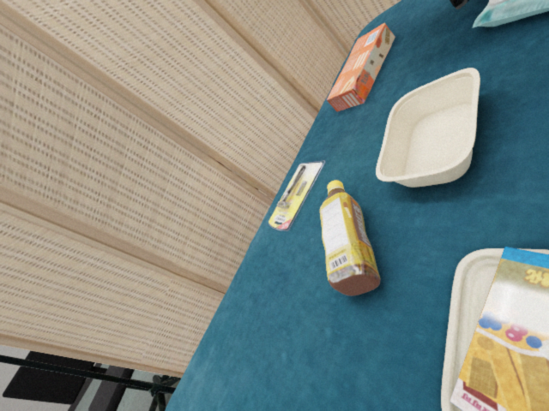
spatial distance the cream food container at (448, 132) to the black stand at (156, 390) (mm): 1195
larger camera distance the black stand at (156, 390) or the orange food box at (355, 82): black stand
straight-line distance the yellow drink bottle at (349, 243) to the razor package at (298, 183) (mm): 318
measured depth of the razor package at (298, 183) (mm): 651
